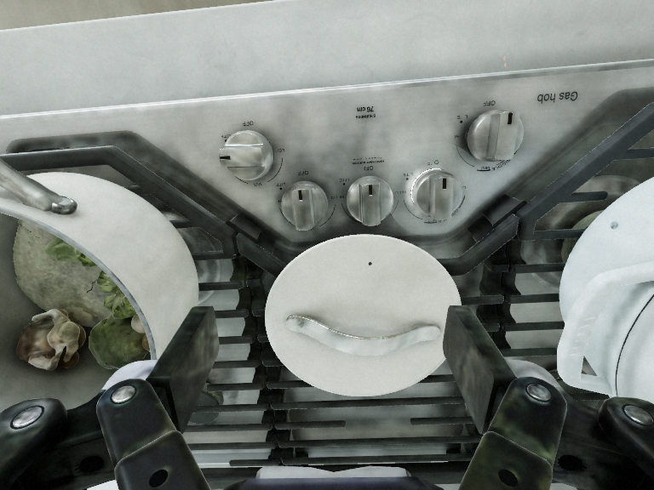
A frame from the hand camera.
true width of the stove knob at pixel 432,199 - 4.4 centimetres
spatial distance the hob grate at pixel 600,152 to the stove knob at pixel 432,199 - 14.1 centimetres
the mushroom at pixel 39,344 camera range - 30.7 centimetres
